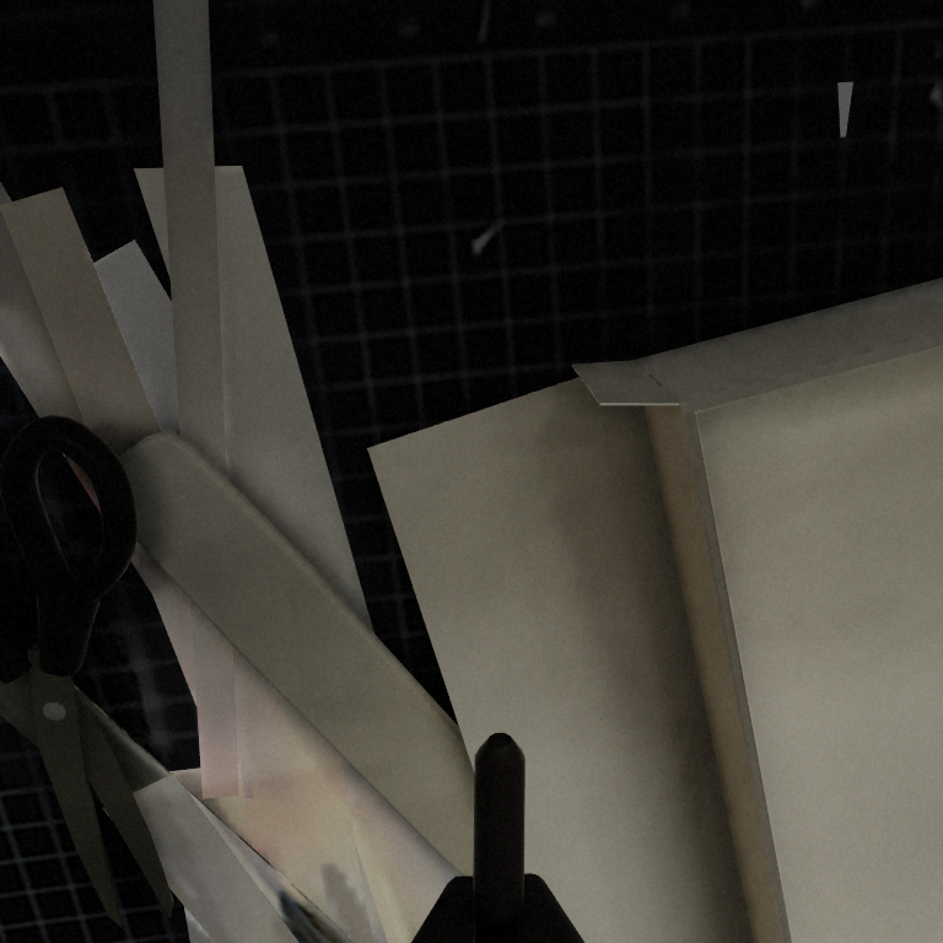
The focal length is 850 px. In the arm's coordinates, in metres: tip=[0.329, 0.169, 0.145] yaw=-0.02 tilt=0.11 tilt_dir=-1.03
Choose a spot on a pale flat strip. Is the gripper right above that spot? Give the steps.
Pale flat strip: at (427, 769)
Where the gripper would land: (470, 596)
Error right in the picture ~ -0.010 m
Error up in the picture ~ -0.047 m
Picture right, in the arm's axes = (cos(yaw), sin(yaw)) = (cos(-0.02), sin(-0.02)) = (1.000, -0.020)
Picture up, in the arm's axes = (-sin(yaw), cos(yaw)) = (0.020, 1.000)
Move = error right * picture right + error up * picture up = -0.010 * (1.000, -0.020) + (-0.047) * (0.020, 1.000) = (-0.011, -0.047) m
New position = tip + move = (0.329, 0.169) + (-0.011, -0.047) = (0.318, 0.122) m
Length of the move = sqrt((-0.011)**2 + (-0.047)**2) = 0.048 m
Lined up (within 0.02 m)? 0.048 >= 0.02, so no
